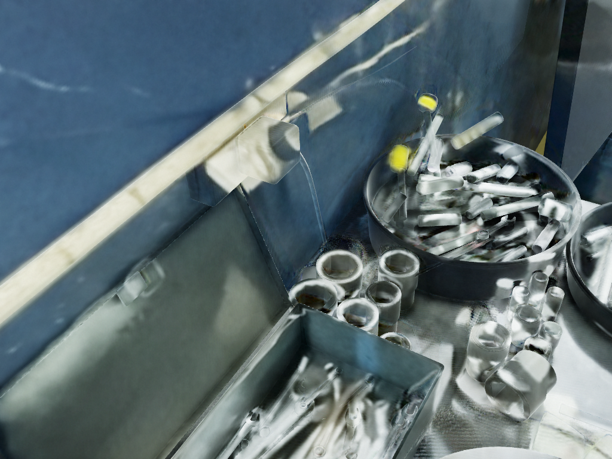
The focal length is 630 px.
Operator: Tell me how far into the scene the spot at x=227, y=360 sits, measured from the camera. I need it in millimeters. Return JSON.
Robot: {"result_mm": 628}
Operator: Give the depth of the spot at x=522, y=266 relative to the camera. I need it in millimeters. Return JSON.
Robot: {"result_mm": 741}
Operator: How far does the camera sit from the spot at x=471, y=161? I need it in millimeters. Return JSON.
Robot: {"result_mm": 952}
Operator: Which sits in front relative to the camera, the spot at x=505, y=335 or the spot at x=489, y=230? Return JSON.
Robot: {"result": "spot at x=505, y=335"}
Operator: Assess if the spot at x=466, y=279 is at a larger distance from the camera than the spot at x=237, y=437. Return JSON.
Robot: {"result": true}
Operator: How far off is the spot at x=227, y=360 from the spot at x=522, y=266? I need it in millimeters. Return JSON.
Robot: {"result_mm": 361}
